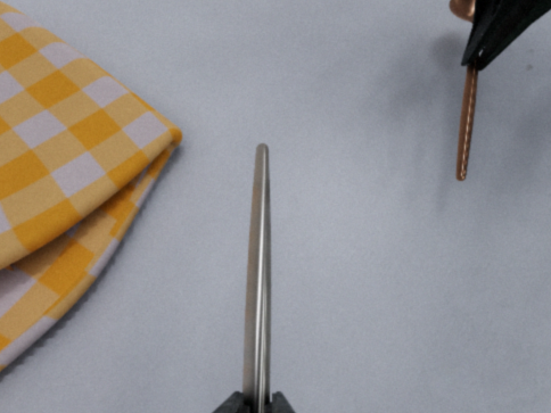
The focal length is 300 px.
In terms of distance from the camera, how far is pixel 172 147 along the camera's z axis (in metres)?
0.232

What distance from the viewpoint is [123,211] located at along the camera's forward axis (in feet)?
0.667

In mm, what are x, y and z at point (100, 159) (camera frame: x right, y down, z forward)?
(-118, -32, 201)

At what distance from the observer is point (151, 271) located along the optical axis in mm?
200

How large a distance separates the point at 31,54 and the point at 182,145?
137 millimetres

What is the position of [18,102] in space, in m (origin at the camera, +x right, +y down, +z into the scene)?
(-0.193, -0.078, 0.223)

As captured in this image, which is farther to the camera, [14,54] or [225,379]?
[14,54]

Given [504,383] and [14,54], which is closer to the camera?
[504,383]

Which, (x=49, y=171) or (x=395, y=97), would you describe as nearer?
(x=49, y=171)

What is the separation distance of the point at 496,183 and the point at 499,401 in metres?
0.149

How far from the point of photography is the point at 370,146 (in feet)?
0.805

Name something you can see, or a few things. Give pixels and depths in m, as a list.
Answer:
- copper spoon (463,115): 0.213 m
- silver utensil (262,335): 0.092 m

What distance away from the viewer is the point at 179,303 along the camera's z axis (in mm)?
192

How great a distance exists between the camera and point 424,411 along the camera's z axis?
169mm

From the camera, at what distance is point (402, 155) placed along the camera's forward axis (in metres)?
0.242

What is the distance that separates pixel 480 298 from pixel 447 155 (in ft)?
0.367

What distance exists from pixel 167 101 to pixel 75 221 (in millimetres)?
132

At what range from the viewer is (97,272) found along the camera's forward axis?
19.0cm
